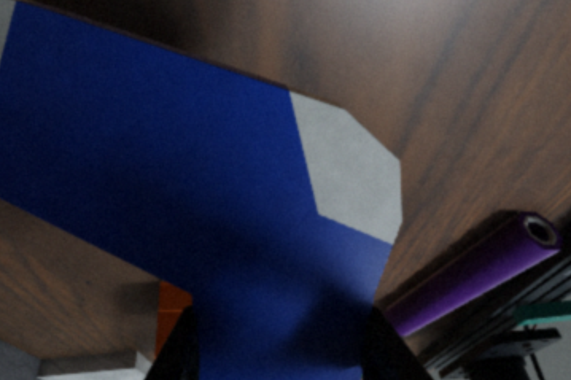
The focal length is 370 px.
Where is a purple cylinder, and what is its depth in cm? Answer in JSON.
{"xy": [425, 299], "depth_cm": 33.3}
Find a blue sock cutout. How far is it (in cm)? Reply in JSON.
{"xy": [140, 110], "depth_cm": 8.2}
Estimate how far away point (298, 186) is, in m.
0.089
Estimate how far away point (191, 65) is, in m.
0.078
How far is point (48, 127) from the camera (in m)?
0.084
